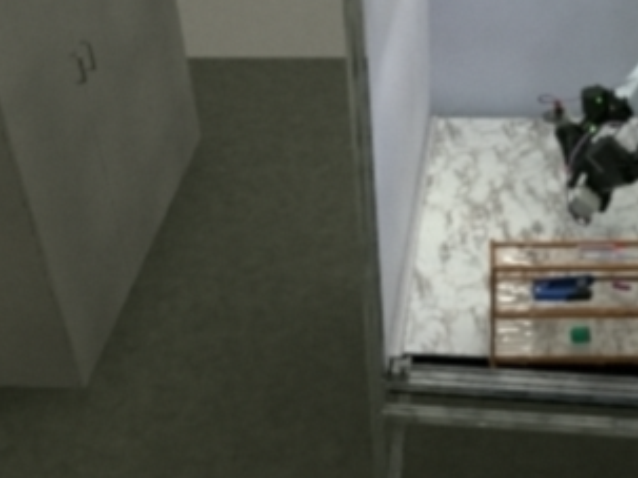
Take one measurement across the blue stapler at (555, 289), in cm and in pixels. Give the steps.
Physical size ≈ 13.1 cm
Endpoints: (530, 292), (587, 287)
Apparent size = √((587 - 530)² + (292 - 287)²) = 57 px
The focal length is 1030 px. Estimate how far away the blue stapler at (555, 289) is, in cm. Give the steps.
Distance from the camera = focal length · physical size / apparent size = 1030 · 13.1 / 57 = 236.7 cm
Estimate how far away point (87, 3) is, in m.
3.444
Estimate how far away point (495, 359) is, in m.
2.368
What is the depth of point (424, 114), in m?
3.146
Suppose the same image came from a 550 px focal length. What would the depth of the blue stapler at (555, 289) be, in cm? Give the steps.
Distance from the camera = focal length · physical size / apparent size = 550 · 13.1 / 57 = 126.4 cm
